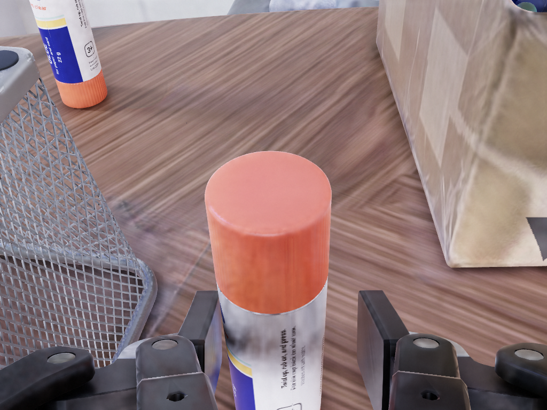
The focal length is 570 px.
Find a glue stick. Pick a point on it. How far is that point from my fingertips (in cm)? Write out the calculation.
Where the fingertips would meet: pixel (288, 324), depth ≈ 16.4 cm
Glue stick: pixel (275, 353), depth ≈ 13.7 cm
Ahead = object depth - fingertip depth = 13.7 - 16.4 = -2.7 cm
Right of the fingertips ≈ -0.4 cm
Down from the fingertips ≈ 0.1 cm
Distance = sqrt(ahead^2 + right^2 + down^2) = sqrt((-2.7)^2 + (-0.4)^2 + 0.1^2) = 2.7 cm
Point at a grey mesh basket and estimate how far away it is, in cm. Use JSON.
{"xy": [16, 65], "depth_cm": 15.1}
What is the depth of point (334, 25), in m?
0.402
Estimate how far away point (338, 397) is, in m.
0.197
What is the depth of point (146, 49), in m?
0.384
